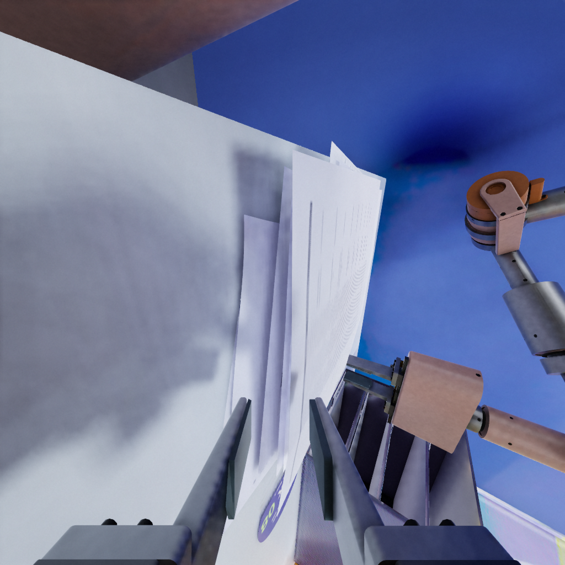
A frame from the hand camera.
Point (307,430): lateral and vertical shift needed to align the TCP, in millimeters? Shift it 23 mm to the right and 56 mm down.
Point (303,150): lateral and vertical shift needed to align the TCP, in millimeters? Shift it 19 mm to the right and 190 mm up.
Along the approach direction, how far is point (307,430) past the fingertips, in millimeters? Approx. 80 mm.
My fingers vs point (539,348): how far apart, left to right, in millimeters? Estimate: 334 mm to the right.
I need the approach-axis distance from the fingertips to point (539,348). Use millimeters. Around 164 mm to go.
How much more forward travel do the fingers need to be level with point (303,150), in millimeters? Close to 62 mm.
